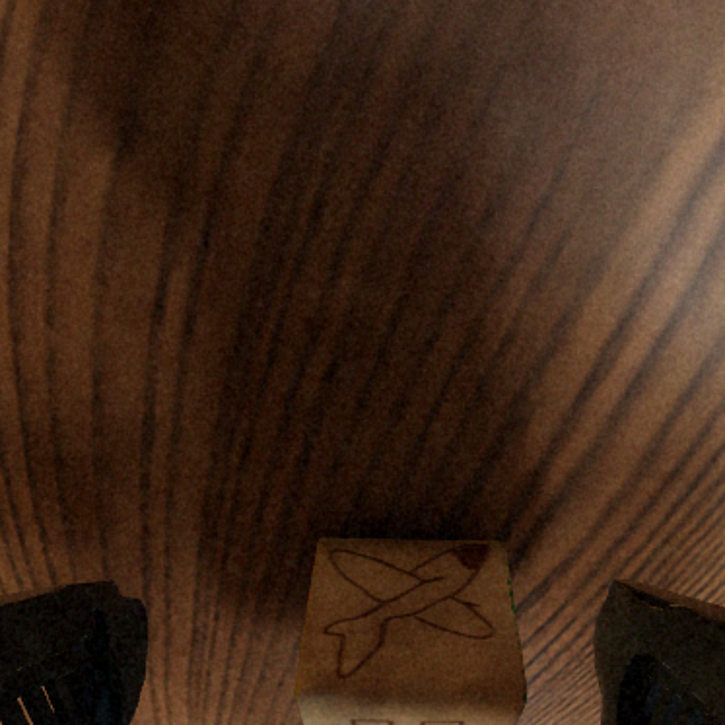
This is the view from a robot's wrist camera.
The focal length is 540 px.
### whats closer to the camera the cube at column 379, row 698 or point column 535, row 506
the cube at column 379, row 698

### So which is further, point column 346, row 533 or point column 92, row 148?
Point column 346, row 533 is the more distant one.

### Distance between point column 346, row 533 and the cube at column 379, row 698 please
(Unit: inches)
It comes to 1.2 in.

